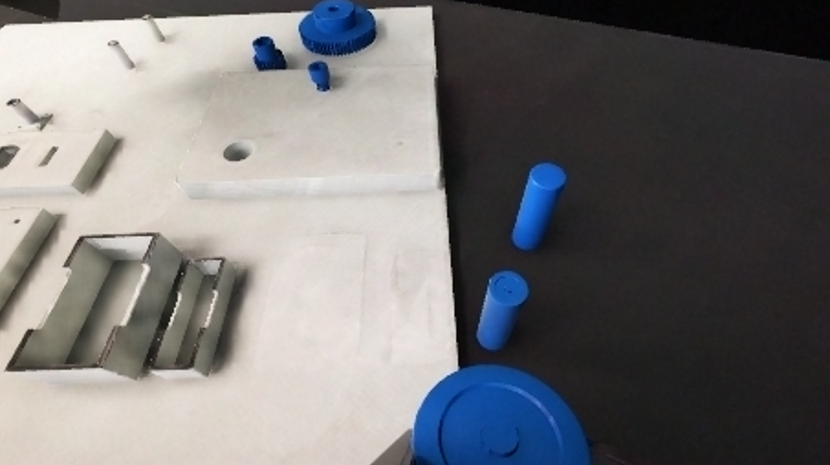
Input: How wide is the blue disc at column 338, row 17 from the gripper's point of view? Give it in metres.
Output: 0.061 meters
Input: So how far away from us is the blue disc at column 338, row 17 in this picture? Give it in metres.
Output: 0.287 meters
